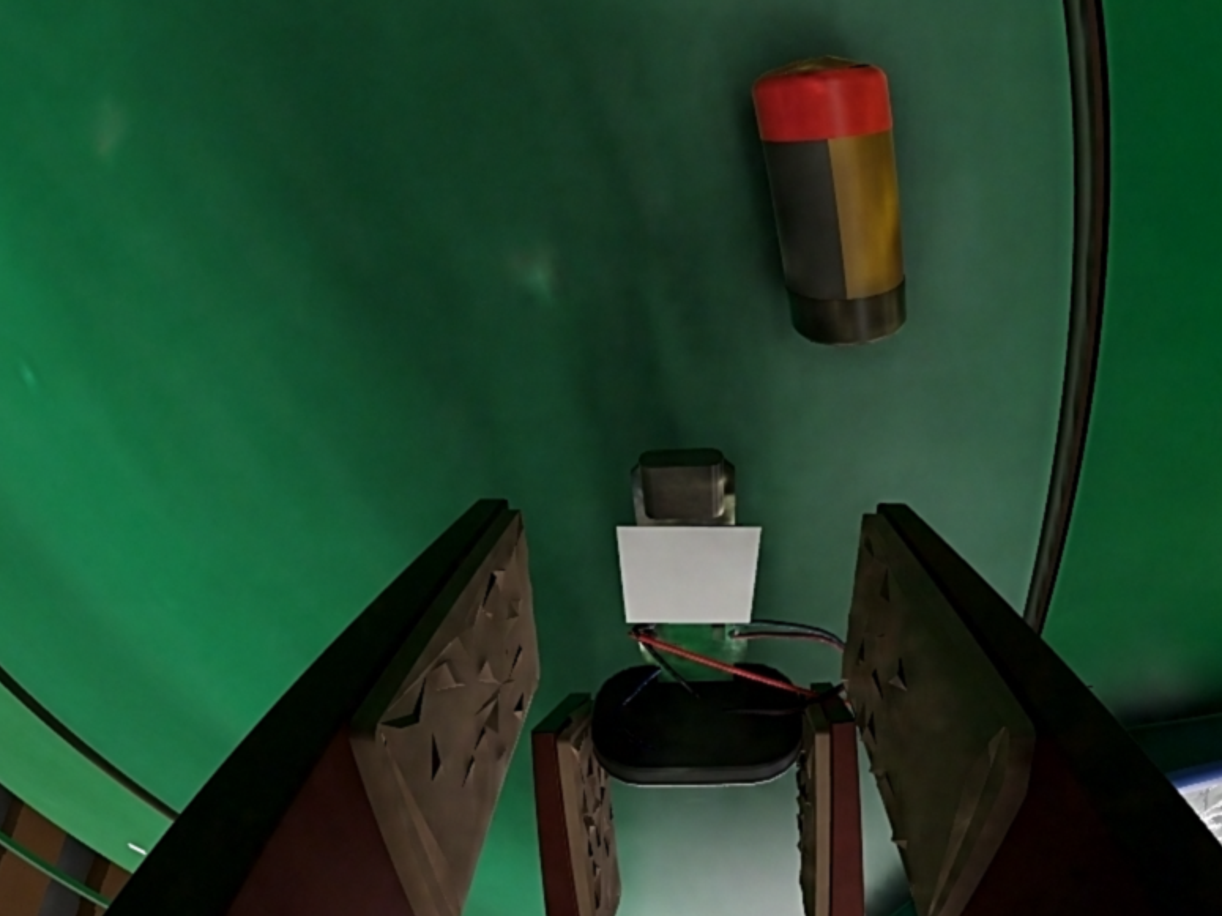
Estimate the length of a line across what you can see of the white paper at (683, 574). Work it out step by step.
Actual size: about 1.7 cm
Opposite edges: (621, 574), (754, 574)
Apparent size = 754 - 621 = 133 px
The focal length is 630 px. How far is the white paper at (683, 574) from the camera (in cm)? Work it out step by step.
Depth = focal length * actual size / apparent size = 630 * 1.7 / 133 = 8.1 cm
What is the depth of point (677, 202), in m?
0.077
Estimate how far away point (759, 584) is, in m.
0.129
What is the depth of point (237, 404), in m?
0.093
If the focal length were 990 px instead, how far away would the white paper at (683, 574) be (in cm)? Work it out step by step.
Depth = focal length * actual size / apparent size = 990 * 1.7 / 133 = 12.7 cm
